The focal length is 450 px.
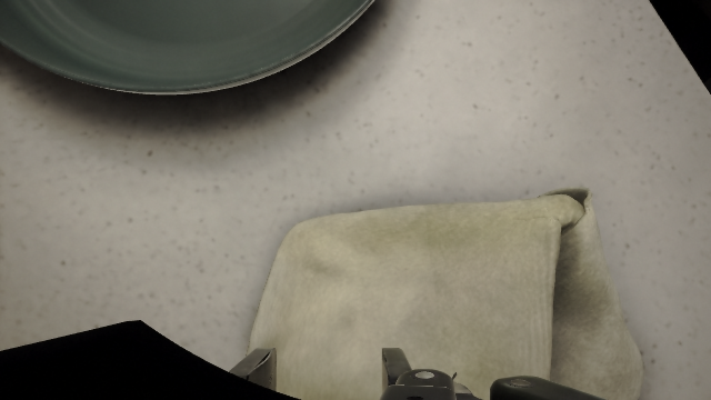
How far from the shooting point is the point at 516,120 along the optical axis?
9.15 inches

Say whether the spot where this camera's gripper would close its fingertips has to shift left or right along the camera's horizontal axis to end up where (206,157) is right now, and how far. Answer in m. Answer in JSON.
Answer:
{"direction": "left", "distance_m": 0.068}

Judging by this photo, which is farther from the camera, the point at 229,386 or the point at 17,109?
the point at 17,109

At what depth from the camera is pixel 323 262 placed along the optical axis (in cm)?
21.2

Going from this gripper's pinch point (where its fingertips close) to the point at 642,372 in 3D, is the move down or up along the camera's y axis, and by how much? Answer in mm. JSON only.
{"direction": "down", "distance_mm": 21}

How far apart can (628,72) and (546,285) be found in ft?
0.442

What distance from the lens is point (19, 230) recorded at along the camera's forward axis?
0.742 ft

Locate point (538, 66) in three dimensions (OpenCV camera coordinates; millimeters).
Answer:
(96, -71, 236)

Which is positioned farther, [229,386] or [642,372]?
[642,372]

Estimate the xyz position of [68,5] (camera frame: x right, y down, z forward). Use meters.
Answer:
(-0.151, -0.103, 0.235)

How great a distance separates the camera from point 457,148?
0.756 ft

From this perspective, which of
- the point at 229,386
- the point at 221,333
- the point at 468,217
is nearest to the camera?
the point at 229,386

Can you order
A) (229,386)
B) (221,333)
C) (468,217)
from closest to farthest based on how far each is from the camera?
(229,386), (468,217), (221,333)

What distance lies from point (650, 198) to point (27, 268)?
1.034 ft

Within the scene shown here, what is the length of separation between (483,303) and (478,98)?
4.29 inches

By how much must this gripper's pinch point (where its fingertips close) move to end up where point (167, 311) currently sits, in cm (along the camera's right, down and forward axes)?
(-8.4, -0.1, 8.1)

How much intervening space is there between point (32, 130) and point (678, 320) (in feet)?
1.113

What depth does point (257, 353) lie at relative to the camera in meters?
0.128

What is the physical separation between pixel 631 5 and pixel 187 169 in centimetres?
25.1

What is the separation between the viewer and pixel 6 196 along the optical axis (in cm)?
22.9

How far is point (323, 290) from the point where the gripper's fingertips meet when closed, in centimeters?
7.2

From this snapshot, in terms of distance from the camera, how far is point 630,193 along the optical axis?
0.227 meters

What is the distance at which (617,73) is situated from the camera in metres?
0.235

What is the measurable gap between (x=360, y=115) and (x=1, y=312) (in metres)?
0.204

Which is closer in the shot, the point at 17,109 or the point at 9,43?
the point at 9,43

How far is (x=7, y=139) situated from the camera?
9.16 inches

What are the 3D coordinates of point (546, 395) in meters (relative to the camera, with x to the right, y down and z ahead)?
(0.035, 0.036, 0.082)
